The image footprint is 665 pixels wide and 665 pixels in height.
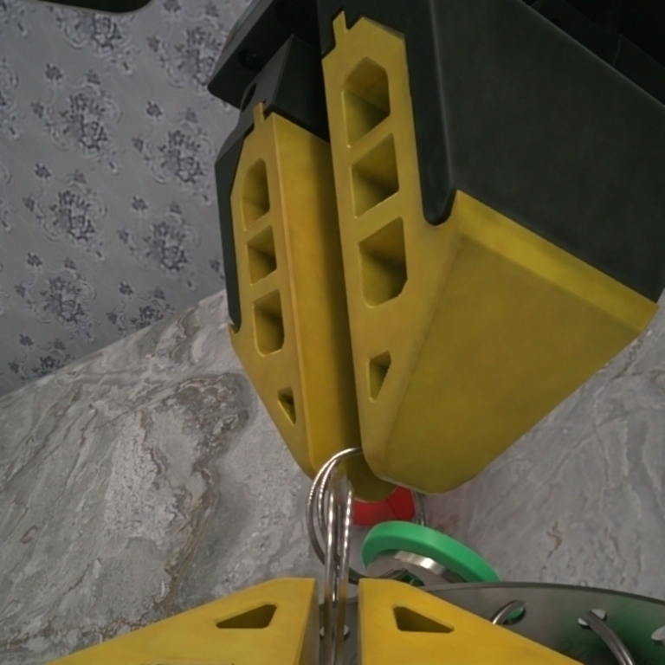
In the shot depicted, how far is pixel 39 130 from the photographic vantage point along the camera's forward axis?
2.198ft

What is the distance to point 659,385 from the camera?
32.2 cm

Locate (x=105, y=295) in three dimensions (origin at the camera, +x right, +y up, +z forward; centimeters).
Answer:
(-21.9, 3.5, 74.4)

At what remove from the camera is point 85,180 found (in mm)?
693

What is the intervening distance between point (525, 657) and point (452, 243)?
0.145 ft

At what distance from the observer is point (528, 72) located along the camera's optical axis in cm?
9.9

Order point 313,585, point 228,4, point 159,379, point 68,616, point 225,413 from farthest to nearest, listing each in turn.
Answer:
1. point 228,4
2. point 159,379
3. point 225,413
4. point 68,616
5. point 313,585

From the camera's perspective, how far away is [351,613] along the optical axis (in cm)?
9.7

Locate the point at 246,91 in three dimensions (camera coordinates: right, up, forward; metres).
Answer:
(-0.017, 0.047, 0.149)

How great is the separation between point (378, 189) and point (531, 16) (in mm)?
30

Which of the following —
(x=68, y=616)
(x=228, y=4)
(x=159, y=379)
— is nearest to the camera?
(x=68, y=616)

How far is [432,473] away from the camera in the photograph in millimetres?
105

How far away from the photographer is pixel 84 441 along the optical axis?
539 millimetres

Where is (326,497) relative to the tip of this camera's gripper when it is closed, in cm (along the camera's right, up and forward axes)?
(-0.4, -4.4, 27.2)

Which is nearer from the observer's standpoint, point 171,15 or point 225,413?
point 225,413

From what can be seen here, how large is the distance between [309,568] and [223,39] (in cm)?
47.3

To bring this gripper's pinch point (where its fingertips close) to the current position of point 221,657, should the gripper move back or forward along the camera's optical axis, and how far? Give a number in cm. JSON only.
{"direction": "back", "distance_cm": 2.5}

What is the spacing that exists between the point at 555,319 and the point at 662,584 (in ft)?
0.625

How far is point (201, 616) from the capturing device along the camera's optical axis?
0.077m

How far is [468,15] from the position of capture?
0.095 m

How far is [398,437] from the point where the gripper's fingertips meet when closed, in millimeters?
23

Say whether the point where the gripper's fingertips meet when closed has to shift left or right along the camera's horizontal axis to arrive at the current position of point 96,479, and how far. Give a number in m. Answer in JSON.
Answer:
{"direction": "left", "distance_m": 0.149}

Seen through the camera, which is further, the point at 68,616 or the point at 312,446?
the point at 68,616

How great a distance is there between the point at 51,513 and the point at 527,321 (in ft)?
1.455

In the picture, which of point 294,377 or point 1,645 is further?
point 1,645

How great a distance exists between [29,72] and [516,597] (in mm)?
666

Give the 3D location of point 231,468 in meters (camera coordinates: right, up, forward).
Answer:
(-0.055, -0.075, 0.423)
